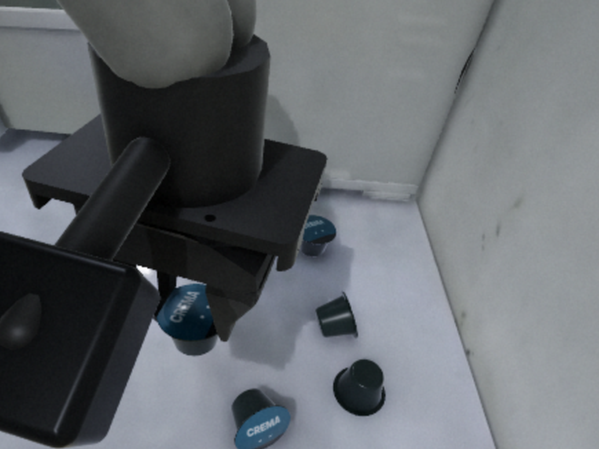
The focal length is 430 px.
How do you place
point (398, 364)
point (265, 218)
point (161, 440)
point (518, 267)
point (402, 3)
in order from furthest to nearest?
point (402, 3), point (398, 364), point (518, 267), point (161, 440), point (265, 218)

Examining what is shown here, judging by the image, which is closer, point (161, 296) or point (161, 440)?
point (161, 296)

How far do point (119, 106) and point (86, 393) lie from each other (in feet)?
0.274

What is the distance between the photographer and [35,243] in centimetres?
10.3

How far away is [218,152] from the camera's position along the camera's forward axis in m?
0.141

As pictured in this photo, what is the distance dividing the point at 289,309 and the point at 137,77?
268mm

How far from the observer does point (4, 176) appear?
0.440m

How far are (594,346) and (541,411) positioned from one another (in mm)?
59

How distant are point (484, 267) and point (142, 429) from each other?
0.274 m

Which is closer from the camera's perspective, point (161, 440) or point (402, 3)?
point (161, 440)

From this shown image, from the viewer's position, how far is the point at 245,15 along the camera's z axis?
0.141 m

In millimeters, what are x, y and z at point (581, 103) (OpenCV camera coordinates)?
(160, -67, 256)

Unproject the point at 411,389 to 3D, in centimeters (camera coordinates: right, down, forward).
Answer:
(8.4, 12.5, 32.0)

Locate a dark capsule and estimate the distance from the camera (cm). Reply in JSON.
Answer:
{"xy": [335, 310], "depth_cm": 33.1}

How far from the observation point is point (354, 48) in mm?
390

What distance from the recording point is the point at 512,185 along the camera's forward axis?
314 mm

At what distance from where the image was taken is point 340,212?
0.466 meters

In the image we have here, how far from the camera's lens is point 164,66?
11.8 cm
